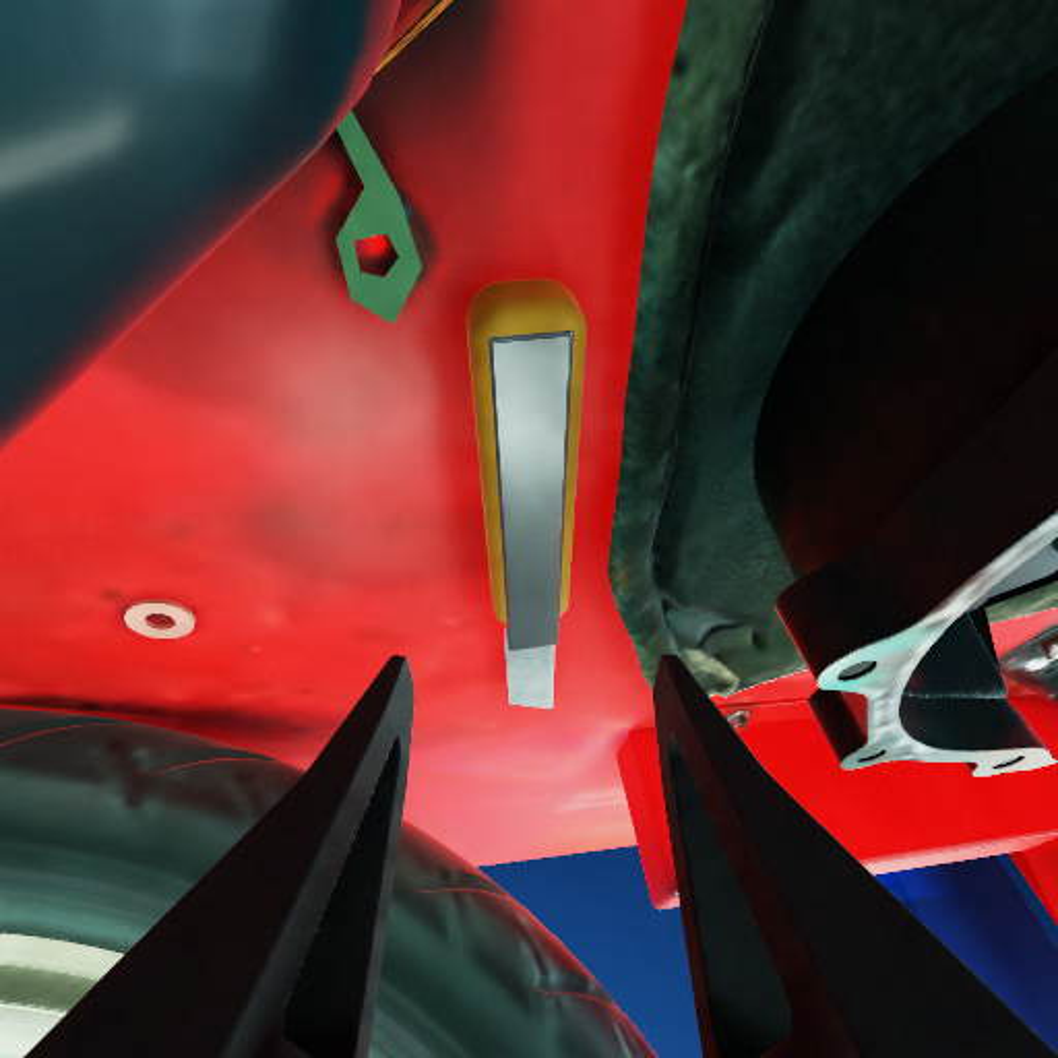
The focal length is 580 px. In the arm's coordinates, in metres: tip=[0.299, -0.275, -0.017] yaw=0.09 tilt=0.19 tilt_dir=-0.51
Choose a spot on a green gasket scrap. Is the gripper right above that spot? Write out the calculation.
Green gasket scrap: at (383, 215)
Where the gripper would land: (507, 524)
Offset right in the picture ≈ -0.019 m
Offset up in the picture ≈ 0.070 m
Picture right, in the arm's axes = (cos(yaw), sin(yaw)) = (cos(0.09), sin(0.09)) = (0.996, 0.090)
Picture up, in the arm's axes = (-sin(yaw), cos(yaw)) = (-0.090, 0.996)
Move = offset right * picture right + offset up * picture up = -0.019 * (0.996, 0.090) + 0.070 * (-0.090, 0.996) = (-0.025, 0.068) m
New position = tip + move = (0.299, -0.275) + (-0.025, 0.068) = (0.274, -0.207) m
Distance to move = sqrt((-0.025)^2 + 0.068^2) = 0.072 m
Lined up (within 0.02 m)? 0.072 >= 0.02, so no
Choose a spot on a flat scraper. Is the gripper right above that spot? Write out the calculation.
Flat scraper: at (540, 341)
Where the gripper would land: (507, 524)
Offset right in the picture ≈ 0.008 m
Offset up in the picture ≈ 0.051 m
Picture right, in the arm's axes = (cos(yaw), sin(yaw)) = (cos(0.09), sin(0.09)) = (0.996, 0.090)
Picture up, in the arm's axes = (-sin(yaw), cos(yaw)) = (-0.090, 0.996)
Move = offset right * picture right + offset up * picture up = 0.008 * (0.996, 0.090) + 0.051 * (-0.090, 0.996) = (0.003, 0.052) m
New position = tip + move = (0.299, -0.275) + (0.003, 0.052) = (0.302, -0.223) m
Distance to move = sqrt(0.003^2 + 0.052^2) = 0.052 m
Lined up (within 0.02 m)? 0.052 >= 0.02, so no
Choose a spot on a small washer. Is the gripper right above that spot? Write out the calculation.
Small washer: at (135, 614)
Where the gripper would land: (507, 524)
Offset right in the picture ≈ -0.111 m
Offset up in the picture ≈ -0.036 m
Picture right, in the arm's axes = (cos(yaw), sin(yaw)) = (cos(0.09), sin(0.09)) = (0.996, 0.090)
Picture up, in the arm's axes = (-sin(yaw), cos(yaw)) = (-0.090, 0.996)
Move = offset right * picture right + offset up * picture up = -0.111 * (0.996, 0.090) + (-0.036) * (-0.090, 0.996) = (-0.107, -0.046) m
New position = tip + move = (0.299, -0.275) + (-0.107, -0.046) = (0.192, -0.321) m
Distance to move = sqrt((-0.107)^2 + (-0.046)^2) = 0.116 m
Lined up (within 0.02 m)? 0.116 >= 0.02, so no
